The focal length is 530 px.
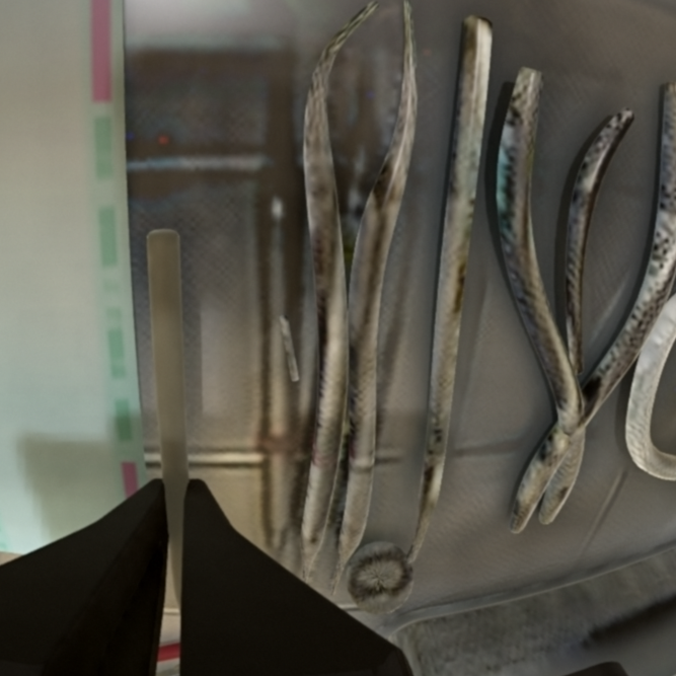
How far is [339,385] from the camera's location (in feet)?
0.36

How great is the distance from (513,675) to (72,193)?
180 mm

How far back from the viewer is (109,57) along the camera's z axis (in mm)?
76

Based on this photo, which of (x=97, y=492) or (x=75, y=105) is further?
(x=97, y=492)

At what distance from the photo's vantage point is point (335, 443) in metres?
0.12

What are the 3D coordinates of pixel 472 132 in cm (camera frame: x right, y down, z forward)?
(2.6, -3.7, 9.1)

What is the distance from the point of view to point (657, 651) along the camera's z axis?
0.14 meters

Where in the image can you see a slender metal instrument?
[326, 411]

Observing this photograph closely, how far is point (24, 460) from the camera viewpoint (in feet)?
0.36

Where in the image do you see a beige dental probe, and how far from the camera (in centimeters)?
(166, 294), 8.1 centimeters

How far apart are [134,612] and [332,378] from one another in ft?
0.20

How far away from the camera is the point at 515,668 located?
0.476 feet

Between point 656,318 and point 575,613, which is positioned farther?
point 575,613

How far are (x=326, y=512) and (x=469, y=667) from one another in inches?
3.17

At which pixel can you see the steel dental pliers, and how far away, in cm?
[555,457], 13.5 cm

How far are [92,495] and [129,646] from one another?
0.162 ft

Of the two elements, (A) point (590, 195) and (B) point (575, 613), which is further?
(B) point (575, 613)

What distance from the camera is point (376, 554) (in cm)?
14.3

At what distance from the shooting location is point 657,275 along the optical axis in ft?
0.38

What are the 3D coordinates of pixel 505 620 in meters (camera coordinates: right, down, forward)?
(0.062, 0.097, 0.165)
